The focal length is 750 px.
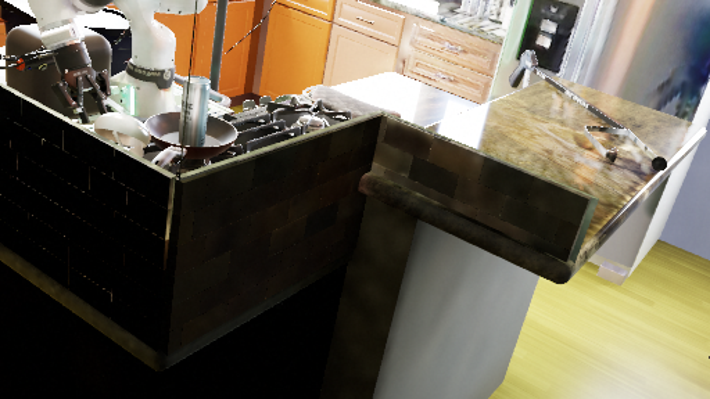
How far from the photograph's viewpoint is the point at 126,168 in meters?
1.056

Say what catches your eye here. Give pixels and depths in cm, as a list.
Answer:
- grate (318, 104): 212.8 cm

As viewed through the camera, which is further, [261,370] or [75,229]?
[261,370]

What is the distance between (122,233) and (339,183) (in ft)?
1.360

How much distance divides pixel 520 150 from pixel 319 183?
61.0cm

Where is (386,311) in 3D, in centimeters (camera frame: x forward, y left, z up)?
(152.7, -6.3, -22.7)

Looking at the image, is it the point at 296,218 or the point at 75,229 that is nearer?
the point at 75,229

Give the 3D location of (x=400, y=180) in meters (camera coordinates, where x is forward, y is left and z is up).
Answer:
(1.416, -0.085, 0.035)

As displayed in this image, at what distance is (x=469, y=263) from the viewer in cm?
180.8

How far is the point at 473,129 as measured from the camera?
5.870 ft

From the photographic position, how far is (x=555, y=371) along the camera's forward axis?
2829 millimetres

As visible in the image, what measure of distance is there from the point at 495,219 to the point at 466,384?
1089 mm

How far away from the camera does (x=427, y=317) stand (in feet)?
5.609

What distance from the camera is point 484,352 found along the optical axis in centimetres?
230.0

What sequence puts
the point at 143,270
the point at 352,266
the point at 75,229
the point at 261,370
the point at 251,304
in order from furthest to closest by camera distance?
the point at 352,266
the point at 261,370
the point at 251,304
the point at 75,229
the point at 143,270

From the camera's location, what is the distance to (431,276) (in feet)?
5.315

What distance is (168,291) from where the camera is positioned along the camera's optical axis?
42.91 inches

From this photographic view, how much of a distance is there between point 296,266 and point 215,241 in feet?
0.858
